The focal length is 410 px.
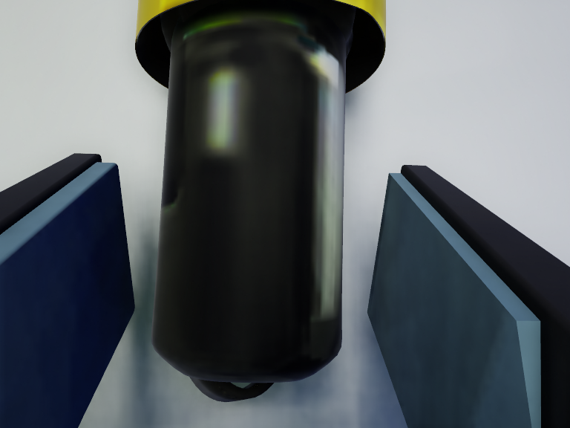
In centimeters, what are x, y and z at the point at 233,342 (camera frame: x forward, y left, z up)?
(5.6, 0.7, -1.8)

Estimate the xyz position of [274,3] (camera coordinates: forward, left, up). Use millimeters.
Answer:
(63, 2, 32)

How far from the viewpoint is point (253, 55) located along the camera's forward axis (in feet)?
0.203

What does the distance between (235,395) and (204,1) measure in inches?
2.70

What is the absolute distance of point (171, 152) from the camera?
2.62 inches

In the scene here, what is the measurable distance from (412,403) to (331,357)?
0.53 inches

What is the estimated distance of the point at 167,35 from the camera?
0.245 feet

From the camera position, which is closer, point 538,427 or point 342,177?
point 538,427

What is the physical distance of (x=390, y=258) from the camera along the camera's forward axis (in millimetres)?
66

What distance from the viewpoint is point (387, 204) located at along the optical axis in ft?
0.222

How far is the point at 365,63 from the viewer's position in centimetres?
8.4

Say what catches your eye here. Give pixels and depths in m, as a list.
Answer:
- yellow umbrella (252, 222): 0.058 m

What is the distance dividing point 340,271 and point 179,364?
29 mm

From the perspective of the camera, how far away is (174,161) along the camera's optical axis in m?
0.065

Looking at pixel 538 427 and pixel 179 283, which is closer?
pixel 538 427

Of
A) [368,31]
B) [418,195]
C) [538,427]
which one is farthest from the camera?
[368,31]

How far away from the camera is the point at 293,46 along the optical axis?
0.063 metres

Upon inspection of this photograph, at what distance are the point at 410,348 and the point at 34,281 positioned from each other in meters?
0.046
